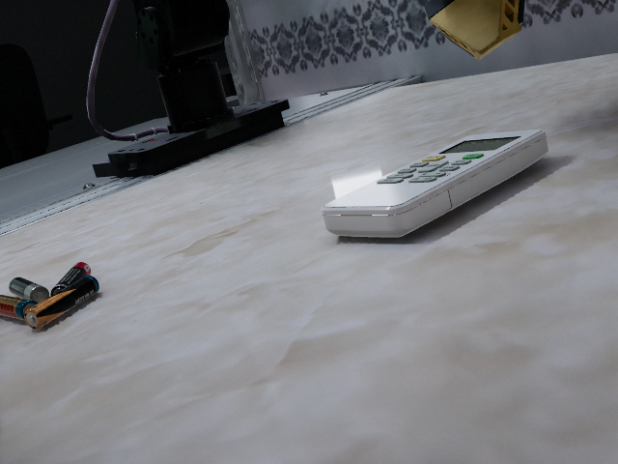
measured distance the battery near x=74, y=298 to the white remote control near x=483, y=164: 0.207 m.
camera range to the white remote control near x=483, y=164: 0.400 m.
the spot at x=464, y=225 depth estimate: 0.368 m.
